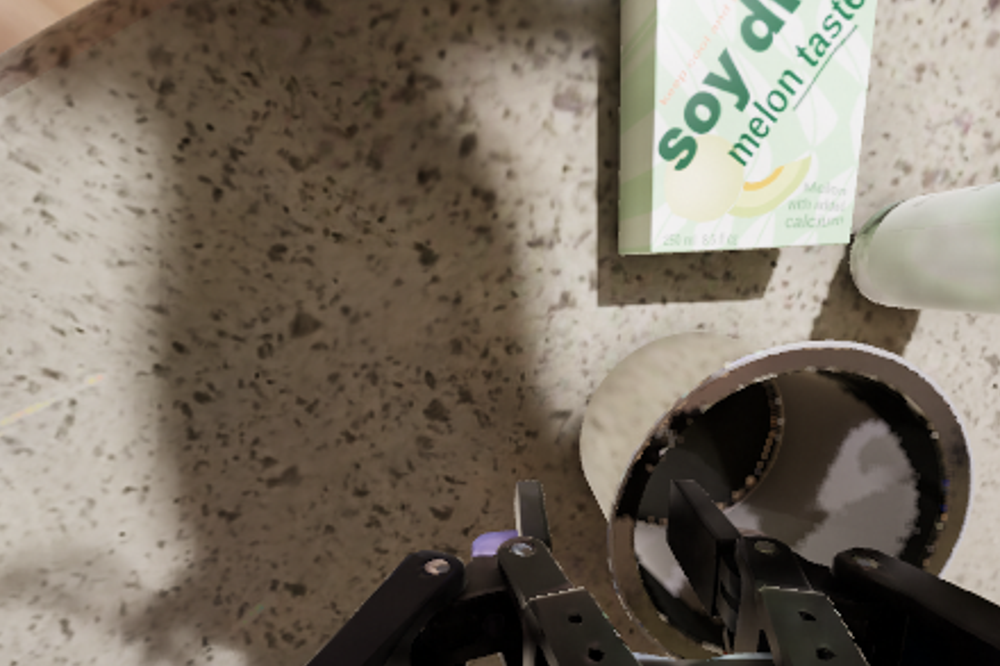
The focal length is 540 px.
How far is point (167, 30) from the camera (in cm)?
17.9
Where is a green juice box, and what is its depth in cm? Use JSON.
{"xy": [782, 107], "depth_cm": 16.3}
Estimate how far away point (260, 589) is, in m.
0.232
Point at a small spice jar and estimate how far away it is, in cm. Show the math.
Location: (985, 262)
Edges: (965, 189), (965, 313)
Apparent size = 313 - 189 = 124 px
True size ~ 3.9 cm
Depth = focal length * true size / apparent size = 540 * 3.9 / 124 = 17.0 cm
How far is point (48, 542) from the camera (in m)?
0.220
